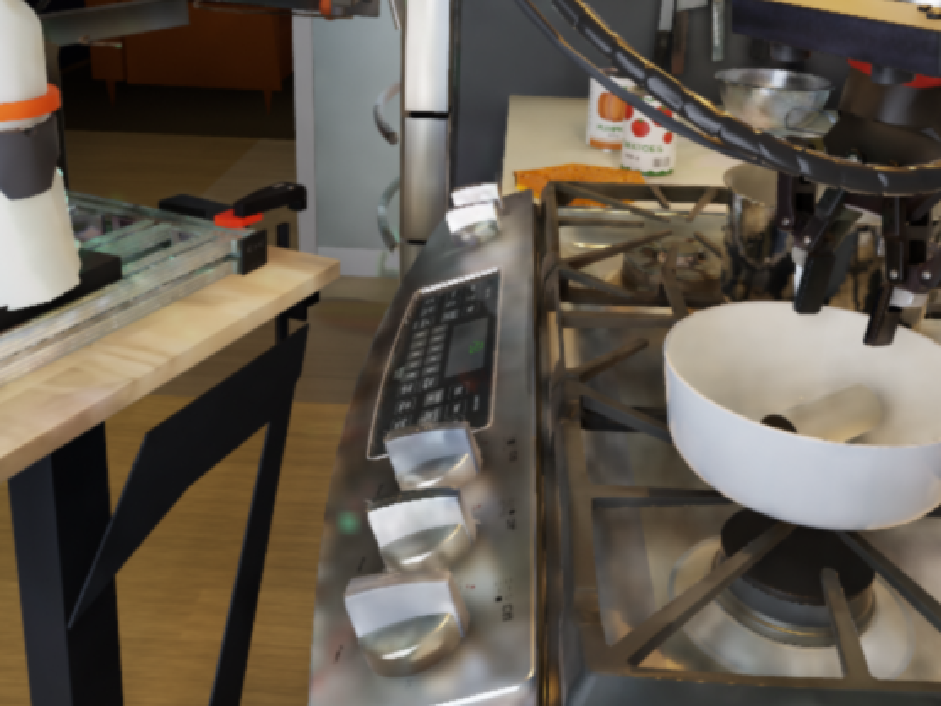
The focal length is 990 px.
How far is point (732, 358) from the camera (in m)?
0.653
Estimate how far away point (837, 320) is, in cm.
64.7
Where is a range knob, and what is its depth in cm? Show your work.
Pixel: (413, 521)
Edges: (376, 542), (471, 515)
Size in the image = √((471 − 376)² + (542 − 515)²) = 99 px
Real size ≈ 5.4 cm
Depth = focal length × real size / size in the image = 990 × 5.4 / 99 = 54.0 cm
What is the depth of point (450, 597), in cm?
47.0
